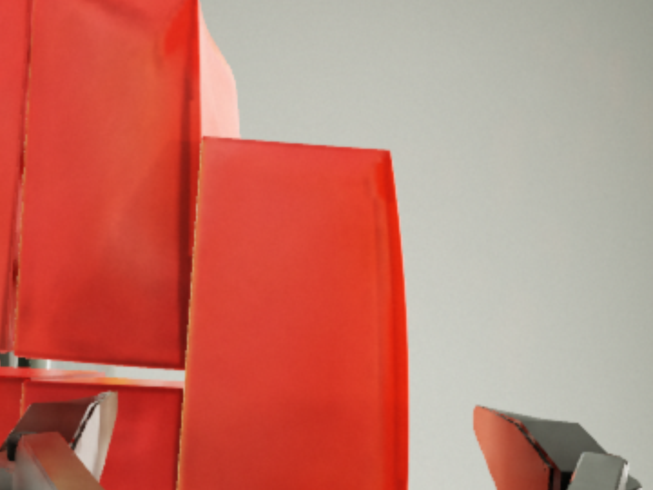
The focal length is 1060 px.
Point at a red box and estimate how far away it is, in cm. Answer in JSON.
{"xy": [332, 450], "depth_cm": 22.1}
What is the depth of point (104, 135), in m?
0.27
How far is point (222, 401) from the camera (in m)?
0.22
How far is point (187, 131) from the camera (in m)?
0.27
